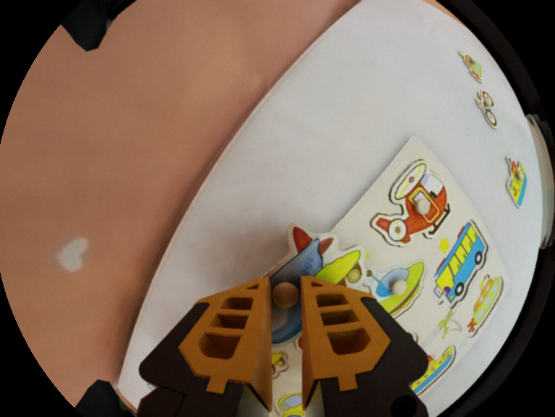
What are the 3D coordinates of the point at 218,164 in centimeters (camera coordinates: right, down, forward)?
(-5.1, -3.8, 16.2)

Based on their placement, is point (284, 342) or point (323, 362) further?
point (284, 342)

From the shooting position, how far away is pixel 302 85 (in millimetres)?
161

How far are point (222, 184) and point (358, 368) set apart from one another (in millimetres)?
154

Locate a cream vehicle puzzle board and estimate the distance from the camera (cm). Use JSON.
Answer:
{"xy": [464, 255], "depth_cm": 11.8}

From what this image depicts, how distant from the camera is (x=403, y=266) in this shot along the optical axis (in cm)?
12.5

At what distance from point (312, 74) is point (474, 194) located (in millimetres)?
205

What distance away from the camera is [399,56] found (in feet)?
0.499

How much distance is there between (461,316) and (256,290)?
201mm

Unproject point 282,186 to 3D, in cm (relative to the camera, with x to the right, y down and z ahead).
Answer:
(0.4, -1.7, 15.2)

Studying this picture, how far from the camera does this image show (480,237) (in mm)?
117

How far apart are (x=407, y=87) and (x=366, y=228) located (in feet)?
0.520

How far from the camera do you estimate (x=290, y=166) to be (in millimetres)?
153

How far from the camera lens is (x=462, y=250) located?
0.119 meters

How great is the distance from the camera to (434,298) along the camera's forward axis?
119 millimetres

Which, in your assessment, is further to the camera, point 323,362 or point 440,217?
point 440,217

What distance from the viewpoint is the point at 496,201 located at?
0.119 m

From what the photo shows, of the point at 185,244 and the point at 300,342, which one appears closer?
the point at 300,342
